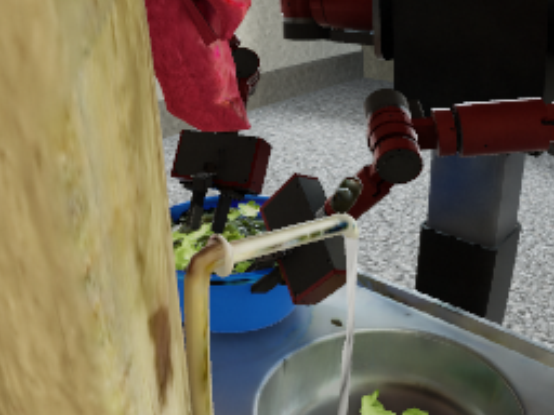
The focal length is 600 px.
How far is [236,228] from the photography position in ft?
3.173

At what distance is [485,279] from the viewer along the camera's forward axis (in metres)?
1.083

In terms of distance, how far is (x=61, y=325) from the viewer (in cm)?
37.0

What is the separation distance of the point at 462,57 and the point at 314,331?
518mm

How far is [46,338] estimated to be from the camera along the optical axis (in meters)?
0.369

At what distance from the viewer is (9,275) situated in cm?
34.8

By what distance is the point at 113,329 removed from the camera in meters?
0.395

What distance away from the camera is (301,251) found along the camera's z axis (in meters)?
0.760

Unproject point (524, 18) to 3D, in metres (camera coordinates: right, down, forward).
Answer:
(0.397, -0.303, 0.873)

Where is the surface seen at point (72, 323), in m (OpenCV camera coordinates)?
(-0.134, 0.076, 0.373)

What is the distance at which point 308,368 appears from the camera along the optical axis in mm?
905

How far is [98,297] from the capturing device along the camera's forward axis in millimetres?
380

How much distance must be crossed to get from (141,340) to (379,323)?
0.592m

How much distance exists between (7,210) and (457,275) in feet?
3.103

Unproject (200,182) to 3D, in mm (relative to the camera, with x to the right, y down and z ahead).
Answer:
(-117, -39, 919)
